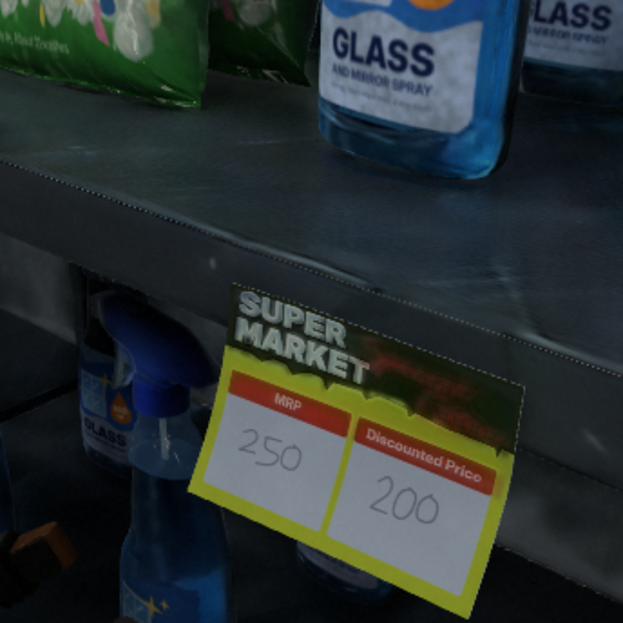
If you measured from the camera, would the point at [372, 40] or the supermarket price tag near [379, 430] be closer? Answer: the supermarket price tag near [379, 430]
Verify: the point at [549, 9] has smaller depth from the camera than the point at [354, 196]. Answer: no
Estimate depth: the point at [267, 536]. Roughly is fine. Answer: 77 cm
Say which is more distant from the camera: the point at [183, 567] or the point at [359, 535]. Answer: the point at [183, 567]
